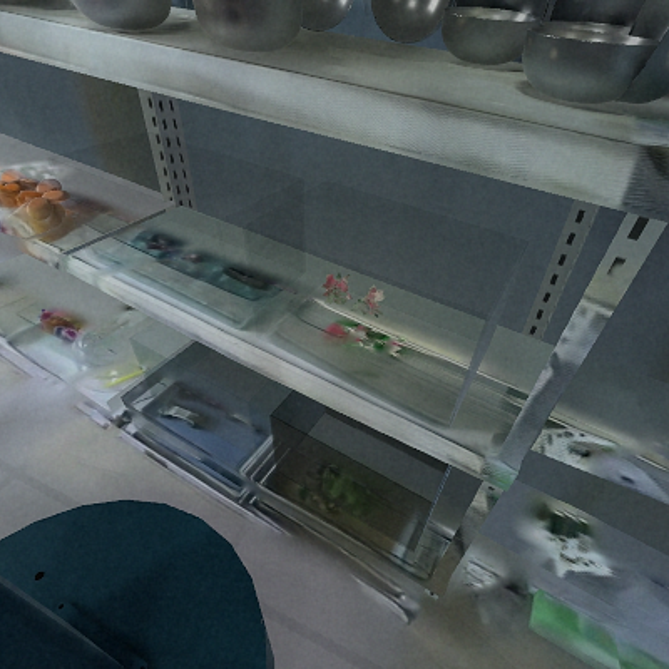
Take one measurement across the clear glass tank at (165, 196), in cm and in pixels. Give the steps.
True span ≈ 29.2 cm
Opposite edges: (132, 277), (188, 144)
Span in the image = √((188 - 132)² + (277 - 144)²) = 144 px
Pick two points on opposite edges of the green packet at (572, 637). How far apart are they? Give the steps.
True span ≈ 8.1 cm
Opposite edges: (565, 650), (586, 615)
Span in the image = √((586 - 565)² + (650 - 615)²) = 41 px
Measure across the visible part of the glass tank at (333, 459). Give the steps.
True span ≈ 36.5 cm
Opposite edges: (271, 428), (433, 509)
Span in the image = √((433 - 271)² + (509 - 428)²) = 181 px
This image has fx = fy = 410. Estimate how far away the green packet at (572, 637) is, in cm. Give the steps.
Distance from the camera = focal length · true span / span in the image = 410 · 8.1 / 41 = 81.0 cm
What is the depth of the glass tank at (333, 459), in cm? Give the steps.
Distance from the camera = focal length · true span / span in the image = 410 · 36.5 / 181 = 82.7 cm
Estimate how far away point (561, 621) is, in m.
0.86
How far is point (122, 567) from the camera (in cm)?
66.3
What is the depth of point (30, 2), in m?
0.57
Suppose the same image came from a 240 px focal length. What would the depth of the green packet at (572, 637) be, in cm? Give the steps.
Distance from the camera = focal length · true span / span in the image = 240 · 8.1 / 41 = 47.4 cm
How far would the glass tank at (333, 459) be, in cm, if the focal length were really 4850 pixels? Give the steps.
Distance from the camera = focal length · true span / span in the image = 4850 · 36.5 / 181 = 978.0 cm
